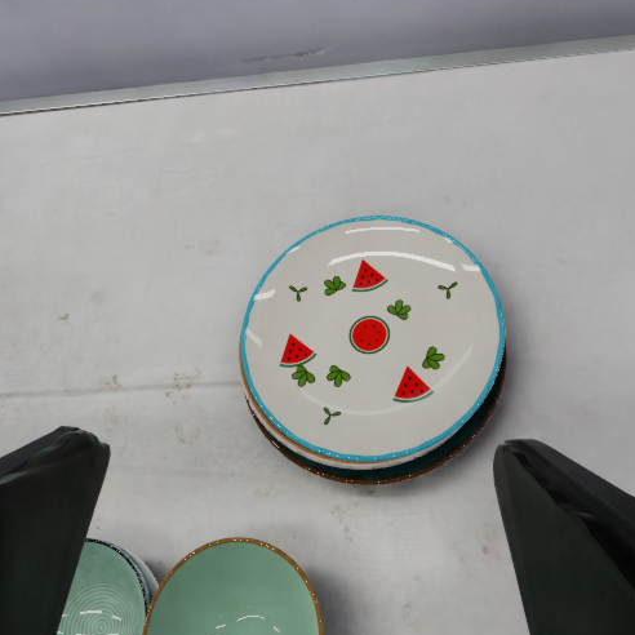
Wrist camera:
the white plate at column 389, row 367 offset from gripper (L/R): 0.059 m right
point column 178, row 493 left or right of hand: left
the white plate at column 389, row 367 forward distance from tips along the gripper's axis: 0.246 m
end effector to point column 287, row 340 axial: 0.277 m
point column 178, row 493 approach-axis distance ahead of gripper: 0.187 m
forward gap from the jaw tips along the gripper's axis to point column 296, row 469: 0.198 m
